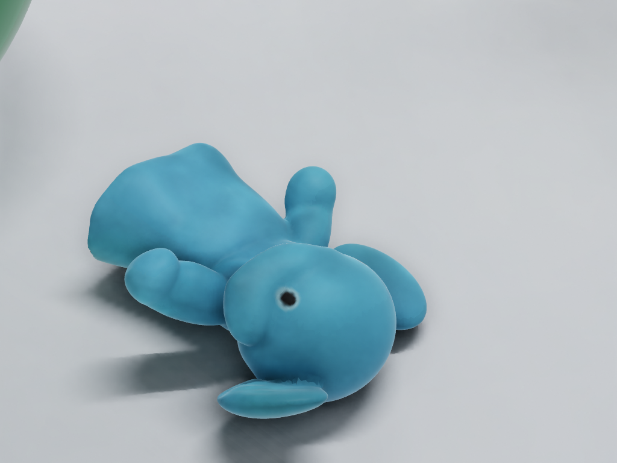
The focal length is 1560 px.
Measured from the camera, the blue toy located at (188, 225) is 39.5 centimeters away.
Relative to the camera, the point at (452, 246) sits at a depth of 43.9 centimeters.
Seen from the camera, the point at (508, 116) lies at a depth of 48.4 centimeters.
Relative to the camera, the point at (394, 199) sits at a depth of 45.2 centimeters.
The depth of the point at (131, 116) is 46.8 centimeters.
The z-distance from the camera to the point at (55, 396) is 38.7 centimeters.
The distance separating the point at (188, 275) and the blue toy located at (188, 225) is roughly 2.1 centimeters.
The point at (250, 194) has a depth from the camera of 41.0 centimeters.
